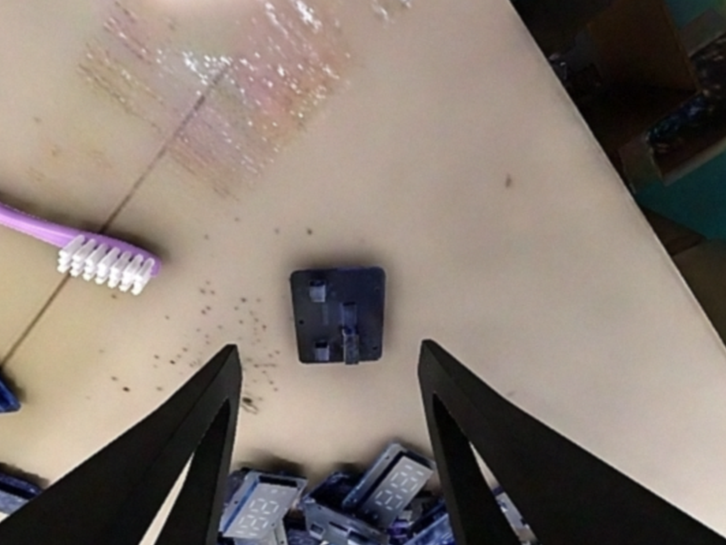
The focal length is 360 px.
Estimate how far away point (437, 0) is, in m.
0.088
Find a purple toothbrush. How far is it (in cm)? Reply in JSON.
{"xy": [100, 262], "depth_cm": 10.4}
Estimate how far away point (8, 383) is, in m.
0.154
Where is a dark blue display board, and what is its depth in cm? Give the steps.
Location: (345, 328)
Edges: (294, 318), (383, 314)
Apparent span = √((383 - 294)² + (318 - 314)²) = 89 px
True span ≈ 3.3 cm
Depth = focal length · true span / apparent span = 360 · 3.3 / 89 = 13.3 cm
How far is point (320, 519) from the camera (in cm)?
18.4
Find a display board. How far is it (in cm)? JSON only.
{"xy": [269, 506], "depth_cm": 17.8}
